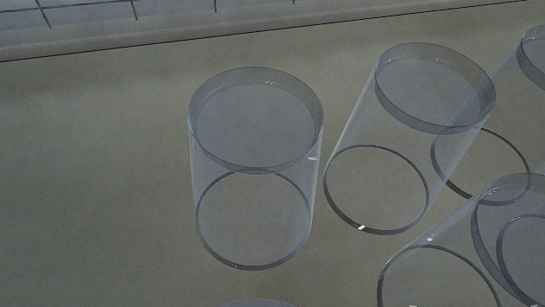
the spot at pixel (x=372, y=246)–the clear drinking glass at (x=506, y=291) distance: 95 millimetres
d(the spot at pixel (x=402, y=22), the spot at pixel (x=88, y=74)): 268 millimetres
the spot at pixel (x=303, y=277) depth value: 184 millimetres
